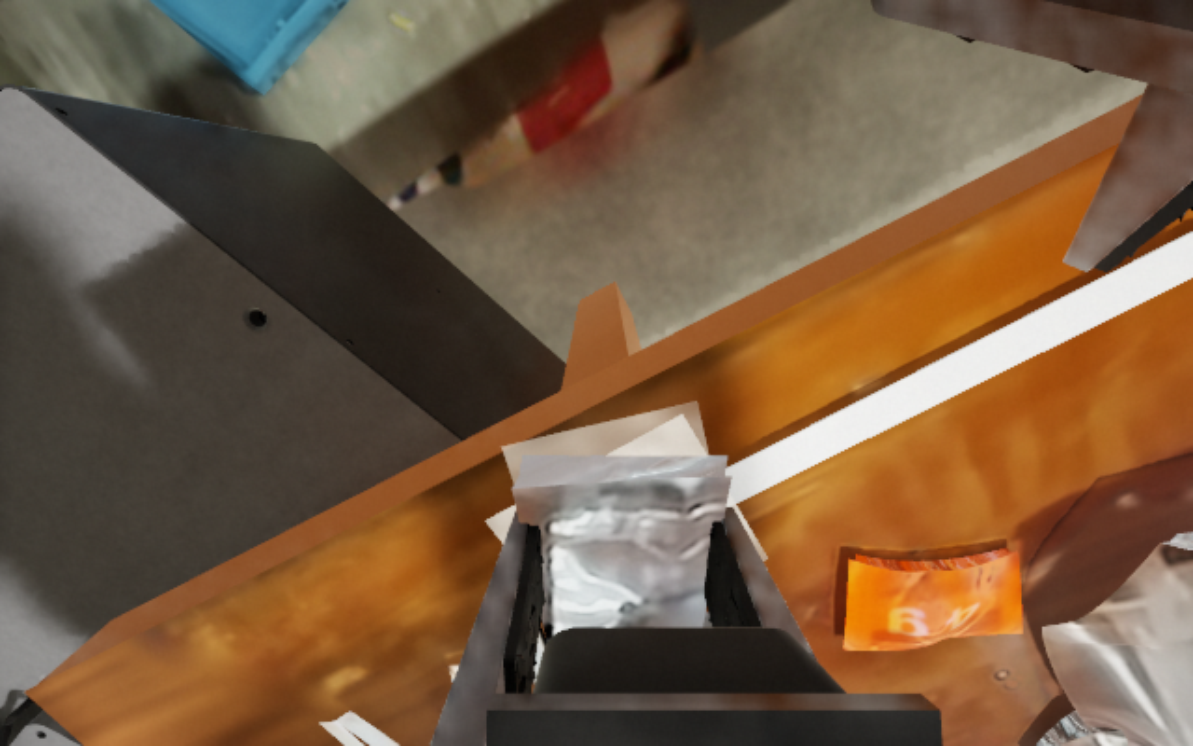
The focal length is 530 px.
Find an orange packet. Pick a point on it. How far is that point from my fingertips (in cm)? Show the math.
Where the fingertips would meet: pixel (624, 553), depth ≈ 13.3 cm
Orange packet: pixel (877, 620), depth ≈ 14.8 cm
Ahead = object depth - fingertip depth = 14.8 - 13.3 = 1.5 cm
Right of the fingertips ≈ 7.1 cm
Down from the fingertips ≈ 2.4 cm
Distance = sqrt(ahead^2 + right^2 + down^2) = sqrt(1.5^2 + 7.1^2 + 2.4^2) = 7.6 cm
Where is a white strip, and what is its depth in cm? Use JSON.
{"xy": [994, 357], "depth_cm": 12.8}
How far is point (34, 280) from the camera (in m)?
0.27
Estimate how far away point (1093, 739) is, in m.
0.16
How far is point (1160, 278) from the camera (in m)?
0.12
